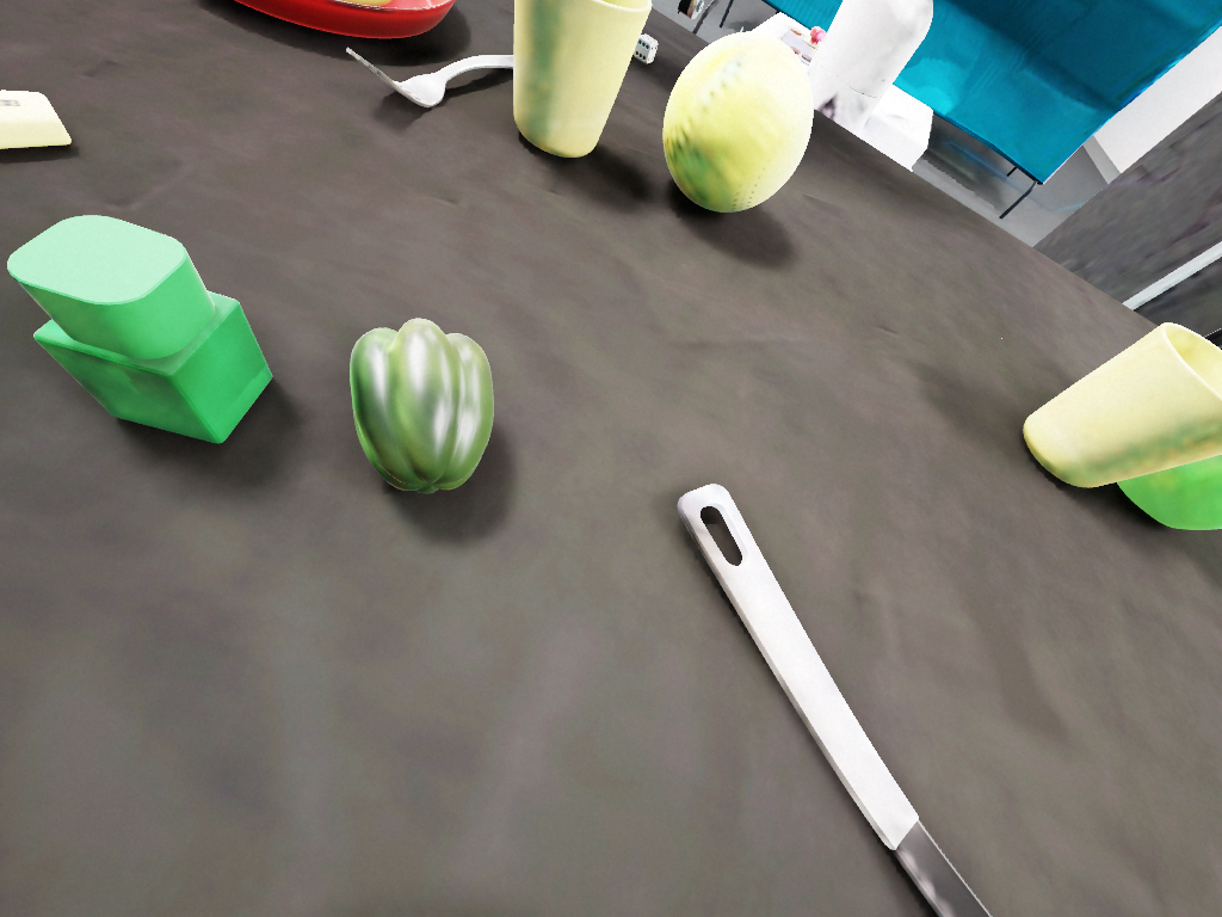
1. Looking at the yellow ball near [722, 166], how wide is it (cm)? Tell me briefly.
About 8.9 cm.
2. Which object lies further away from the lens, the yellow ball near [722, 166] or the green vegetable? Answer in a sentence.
The yellow ball is the farther one.
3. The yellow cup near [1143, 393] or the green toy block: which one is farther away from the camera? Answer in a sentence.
That would be the yellow cup.
